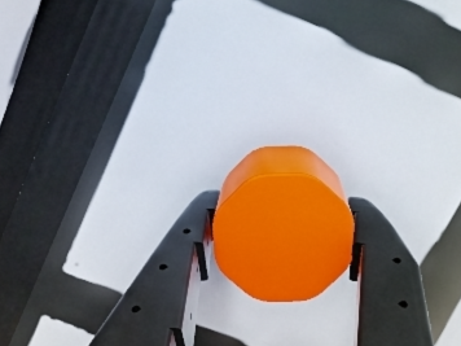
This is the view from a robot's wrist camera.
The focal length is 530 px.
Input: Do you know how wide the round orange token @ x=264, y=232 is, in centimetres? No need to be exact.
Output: 3
